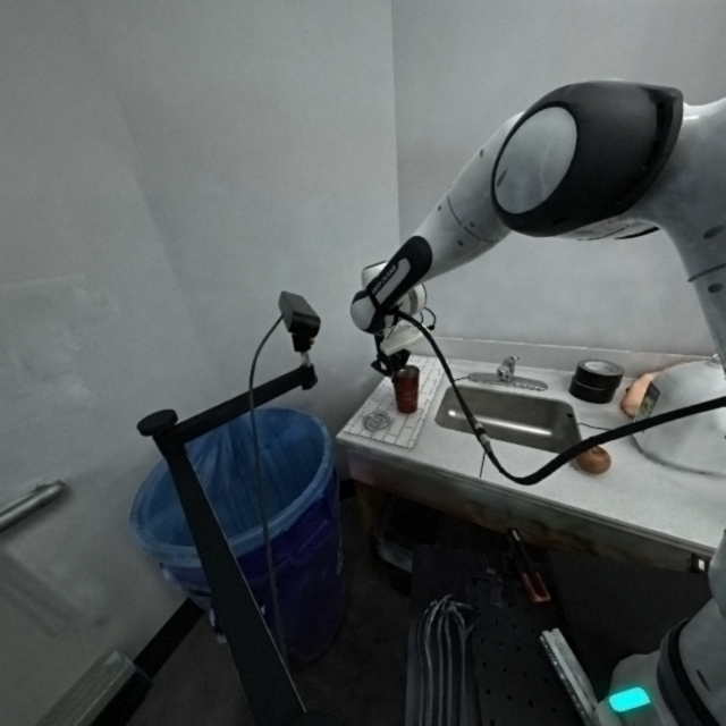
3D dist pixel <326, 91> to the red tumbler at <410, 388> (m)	0.979
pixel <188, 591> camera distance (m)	0.629
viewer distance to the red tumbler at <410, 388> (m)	0.798
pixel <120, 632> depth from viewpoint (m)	0.885
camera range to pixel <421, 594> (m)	0.465
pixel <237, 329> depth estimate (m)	1.046
